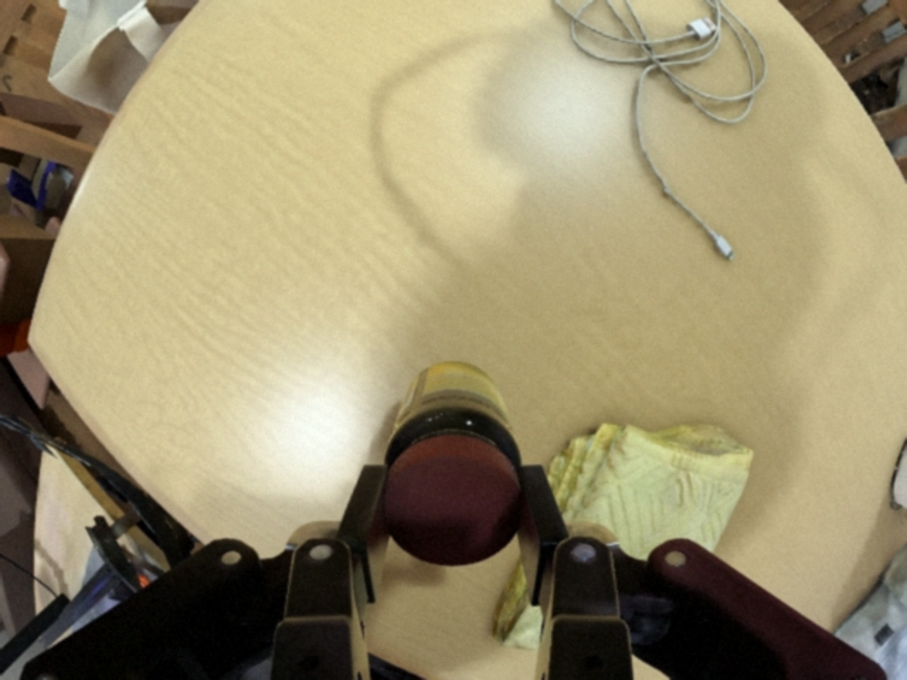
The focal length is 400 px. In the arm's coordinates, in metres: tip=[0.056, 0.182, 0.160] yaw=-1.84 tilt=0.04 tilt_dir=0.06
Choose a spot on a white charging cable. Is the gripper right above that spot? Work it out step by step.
White charging cable: pixel (703, 30)
Going straight down, the gripper lands at: (454, 414)
Gap right in the picture ≈ 0.192 m
Gap up in the picture ≈ 0.270 m
Picture right, in the arm's axes = (cos(yaw), sin(yaw)) = (cos(-1.84), sin(-1.84)) = (-0.266, -0.964)
Picture up, in the arm's axes = (-sin(yaw), cos(yaw)) = (0.964, -0.266)
Move = gap right × picture right + gap up × picture up = 0.192 × (-0.266, -0.964) + 0.270 × (0.964, -0.266) = (0.209, -0.257) m
Target = tip + move = (0.056, 0.182) + (0.209, -0.257) = (0.265, -0.075) m
Distance to move = √(0.209² + (-0.257)²) = 0.331 m
Lined up (within 0.02 m)? 0.331 ≥ 0.02, so no
